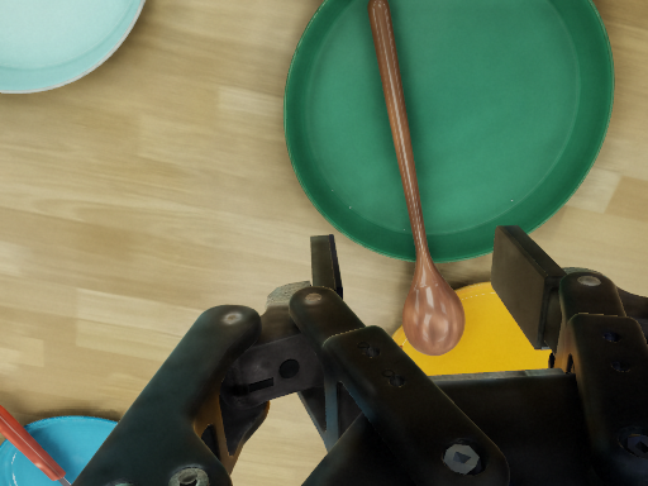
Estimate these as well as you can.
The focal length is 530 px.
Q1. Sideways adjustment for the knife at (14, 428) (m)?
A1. 0.264 left

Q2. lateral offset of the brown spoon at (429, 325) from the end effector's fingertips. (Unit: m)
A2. 0.046 right

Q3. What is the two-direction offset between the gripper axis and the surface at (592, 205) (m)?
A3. 0.153 right and 0.046 down

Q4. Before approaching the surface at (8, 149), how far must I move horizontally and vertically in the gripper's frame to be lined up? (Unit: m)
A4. 0.222 left and 0.011 down

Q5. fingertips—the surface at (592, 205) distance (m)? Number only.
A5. 0.228

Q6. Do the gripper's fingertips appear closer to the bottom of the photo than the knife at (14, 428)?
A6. no

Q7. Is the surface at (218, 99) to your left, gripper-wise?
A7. yes

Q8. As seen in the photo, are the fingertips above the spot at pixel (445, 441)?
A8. yes

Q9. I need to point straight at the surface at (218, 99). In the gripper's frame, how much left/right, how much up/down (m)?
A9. 0.085 left and 0.021 up

